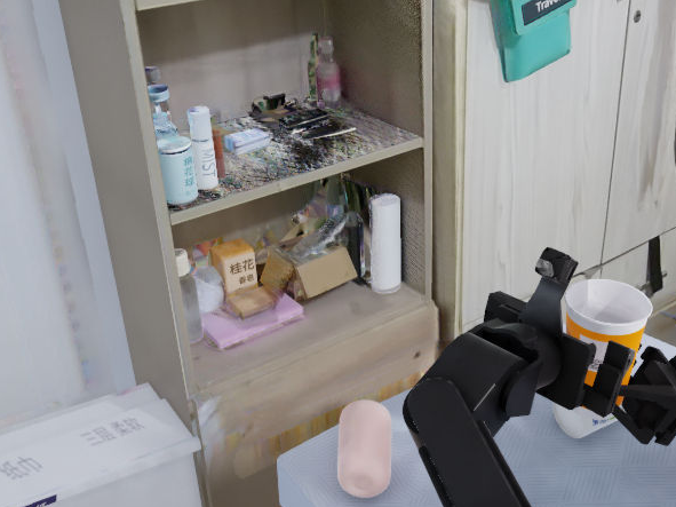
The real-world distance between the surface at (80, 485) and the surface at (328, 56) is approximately 2.7 feet.
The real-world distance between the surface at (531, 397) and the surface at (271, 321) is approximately 2.5 feet.
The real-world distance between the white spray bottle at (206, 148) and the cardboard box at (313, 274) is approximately 1.3 feet.
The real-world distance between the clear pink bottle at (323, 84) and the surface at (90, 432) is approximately 2.4 feet.
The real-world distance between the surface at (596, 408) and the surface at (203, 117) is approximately 2.2 feet.
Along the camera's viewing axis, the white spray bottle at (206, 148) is 3.6 feet out.
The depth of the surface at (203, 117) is 3.6 feet.
